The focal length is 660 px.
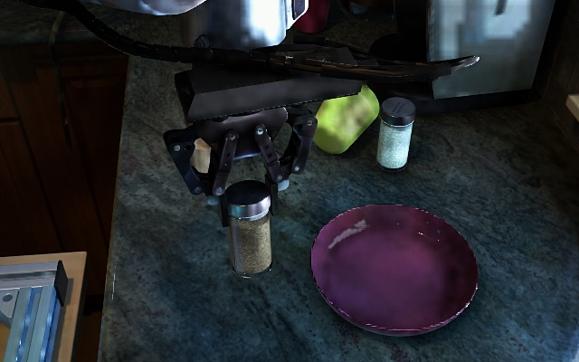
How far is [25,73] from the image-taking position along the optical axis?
1.275m

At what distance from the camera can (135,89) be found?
40.50 inches

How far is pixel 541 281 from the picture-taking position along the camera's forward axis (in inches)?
29.24

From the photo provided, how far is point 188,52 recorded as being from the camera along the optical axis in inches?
18.45

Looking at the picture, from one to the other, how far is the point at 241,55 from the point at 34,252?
1268mm

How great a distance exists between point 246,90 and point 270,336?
313mm

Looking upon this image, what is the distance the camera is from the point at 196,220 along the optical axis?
32.08 inches

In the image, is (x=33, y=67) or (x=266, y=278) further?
(x=33, y=67)

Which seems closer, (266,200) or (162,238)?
(266,200)

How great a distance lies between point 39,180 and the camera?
1431mm

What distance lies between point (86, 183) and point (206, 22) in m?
1.026

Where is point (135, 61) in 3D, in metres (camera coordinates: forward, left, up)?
(1.090, 0.254, 0.197)

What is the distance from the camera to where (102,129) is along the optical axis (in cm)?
136.2

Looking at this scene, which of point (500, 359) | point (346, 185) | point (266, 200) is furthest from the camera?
point (346, 185)

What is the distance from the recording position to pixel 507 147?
0.921 meters

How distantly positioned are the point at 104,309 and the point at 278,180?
0.842ft

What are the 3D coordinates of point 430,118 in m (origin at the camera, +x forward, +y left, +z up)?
(0.971, -0.206, 0.092)
